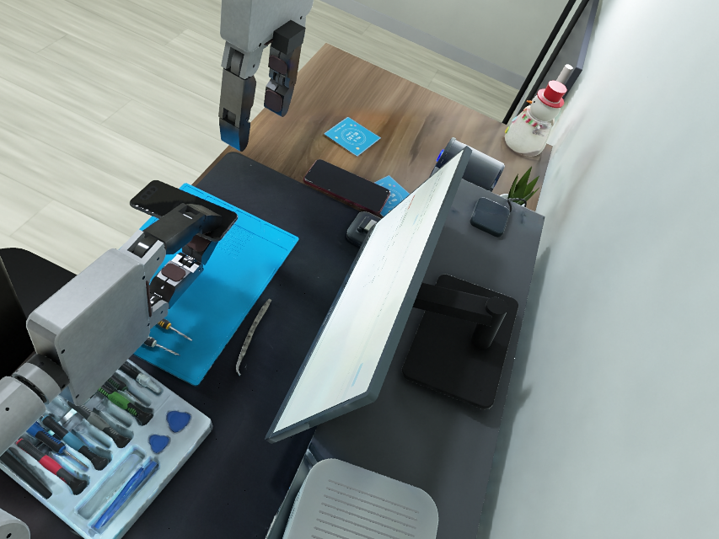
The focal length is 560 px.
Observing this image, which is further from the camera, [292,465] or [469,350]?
[292,465]

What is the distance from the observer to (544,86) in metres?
1.849

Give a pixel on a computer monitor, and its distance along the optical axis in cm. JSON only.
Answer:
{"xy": [356, 365], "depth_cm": 58.3}

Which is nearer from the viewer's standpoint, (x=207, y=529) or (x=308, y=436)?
(x=207, y=529)

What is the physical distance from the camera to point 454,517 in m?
0.594

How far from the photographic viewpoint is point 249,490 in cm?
71.6

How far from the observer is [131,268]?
2.006ft

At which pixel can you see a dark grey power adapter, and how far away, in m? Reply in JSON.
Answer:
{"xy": [483, 215], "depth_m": 0.874}

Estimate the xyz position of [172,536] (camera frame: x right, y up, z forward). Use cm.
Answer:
(-22.2, -31.7, 66.5)

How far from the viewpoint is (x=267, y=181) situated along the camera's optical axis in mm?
1050

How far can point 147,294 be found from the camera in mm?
670

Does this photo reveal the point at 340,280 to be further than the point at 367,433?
Yes

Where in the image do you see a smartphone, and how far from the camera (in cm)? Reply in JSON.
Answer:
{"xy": [333, 177], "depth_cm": 109.0}

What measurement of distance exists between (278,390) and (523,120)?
33.04 inches

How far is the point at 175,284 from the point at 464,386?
39.6 cm

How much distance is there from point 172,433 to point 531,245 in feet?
1.925

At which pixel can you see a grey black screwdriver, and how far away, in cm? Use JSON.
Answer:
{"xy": [120, 443], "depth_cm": 69.4}

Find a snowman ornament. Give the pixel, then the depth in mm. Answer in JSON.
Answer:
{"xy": [546, 102], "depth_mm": 1213}

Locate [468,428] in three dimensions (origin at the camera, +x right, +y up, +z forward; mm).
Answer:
(128, -187, 660)

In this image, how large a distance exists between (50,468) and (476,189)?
718mm

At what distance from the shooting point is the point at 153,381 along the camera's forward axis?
0.753 metres

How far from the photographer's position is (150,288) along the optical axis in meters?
0.745
